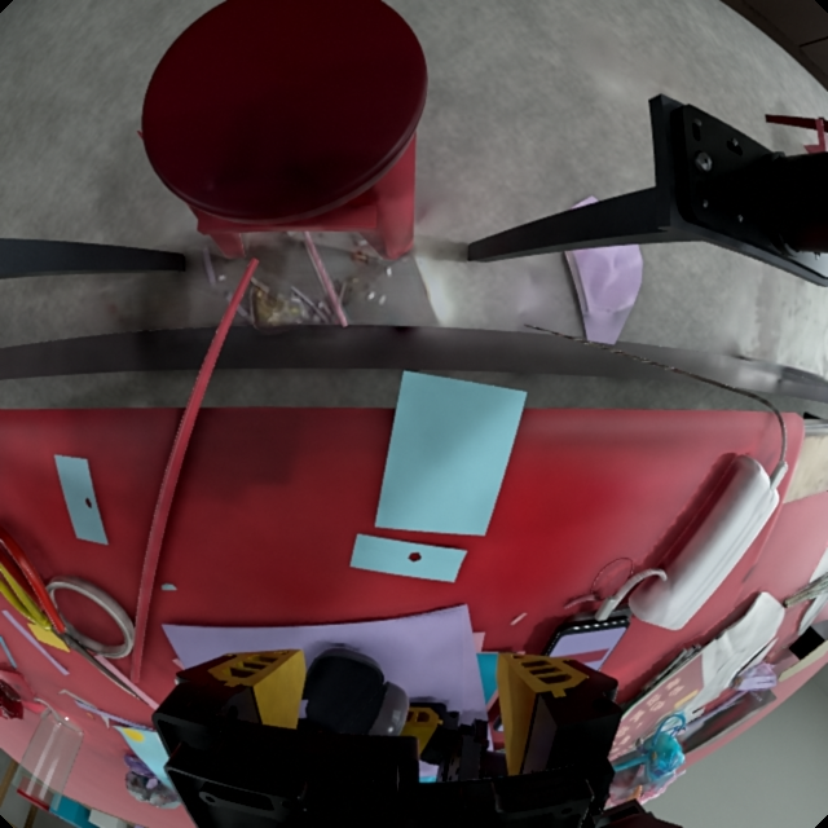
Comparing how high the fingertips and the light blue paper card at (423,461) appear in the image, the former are lower.
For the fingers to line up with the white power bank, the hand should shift 8.8 in to the right.
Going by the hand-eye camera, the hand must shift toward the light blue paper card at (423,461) up.
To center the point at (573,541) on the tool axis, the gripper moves 4.3 in to the right and 1.2 in up.
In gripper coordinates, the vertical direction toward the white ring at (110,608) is down.
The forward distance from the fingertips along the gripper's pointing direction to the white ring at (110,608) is 2.0 in.
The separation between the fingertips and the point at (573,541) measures 5.6 in.
